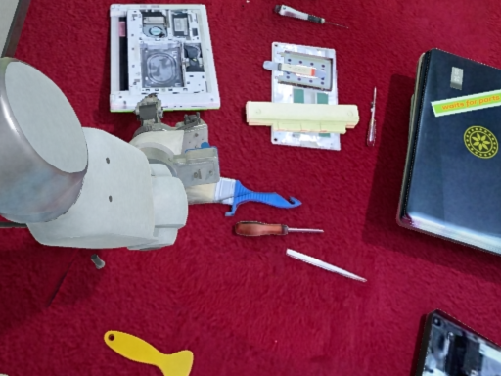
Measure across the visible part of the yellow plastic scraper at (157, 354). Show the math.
Physical span ~ 10.7 cm
Opposite edges: (124, 332), (188, 374)
Span in pixels = sqrt((188 - 124)**2 + (374 - 332)**2) = 77 px
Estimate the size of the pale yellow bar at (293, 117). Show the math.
Physical span ~ 20.0 cm
Opposite edges: (246, 116), (357, 119)
Span in pixels = sqrt((357 - 246)**2 + (119 - 116)**2) = 111 px
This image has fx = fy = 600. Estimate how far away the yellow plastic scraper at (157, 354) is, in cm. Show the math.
Depth = focal length * physical span / span in pixels = 600 * 10.7 / 77 = 83.4 cm
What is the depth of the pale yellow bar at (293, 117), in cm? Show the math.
Depth = focal length * physical span / span in pixels = 600 * 20.0 / 111 = 108.1 cm
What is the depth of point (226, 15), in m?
1.176
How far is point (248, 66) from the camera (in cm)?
112.2
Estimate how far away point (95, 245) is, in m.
0.571
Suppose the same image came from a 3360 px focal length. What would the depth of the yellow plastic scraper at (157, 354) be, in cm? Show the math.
Depth = focal length * physical span / span in pixels = 3360 * 10.7 / 77 = 466.9 cm
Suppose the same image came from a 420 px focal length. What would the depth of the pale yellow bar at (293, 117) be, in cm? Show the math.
Depth = focal length * physical span / span in pixels = 420 * 20.0 / 111 = 75.7 cm
